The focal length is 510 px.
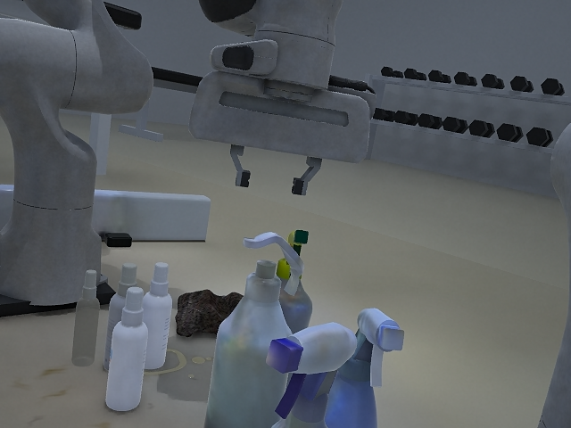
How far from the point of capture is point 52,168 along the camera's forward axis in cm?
70.2

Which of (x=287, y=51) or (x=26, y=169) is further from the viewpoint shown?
(x=26, y=169)

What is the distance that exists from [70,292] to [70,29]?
0.385 m

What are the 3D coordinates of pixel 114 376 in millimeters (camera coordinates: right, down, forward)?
(-182, 174, 540)

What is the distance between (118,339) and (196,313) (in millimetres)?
244

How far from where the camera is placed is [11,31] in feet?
2.105

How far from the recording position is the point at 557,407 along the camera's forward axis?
0.356m

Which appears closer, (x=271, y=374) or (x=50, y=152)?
(x=271, y=374)

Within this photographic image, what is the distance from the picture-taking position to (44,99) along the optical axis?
2.206 feet

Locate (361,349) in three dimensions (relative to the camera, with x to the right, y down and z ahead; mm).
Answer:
(68, 121, 452)

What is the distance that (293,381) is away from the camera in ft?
1.156

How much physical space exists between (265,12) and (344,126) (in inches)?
5.76

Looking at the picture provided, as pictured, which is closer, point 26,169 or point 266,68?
point 266,68

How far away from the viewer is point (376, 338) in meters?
0.415

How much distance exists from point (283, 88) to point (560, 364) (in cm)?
35.4

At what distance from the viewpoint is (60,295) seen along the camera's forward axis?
74.0 centimetres

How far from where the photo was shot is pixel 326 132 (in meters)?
0.559
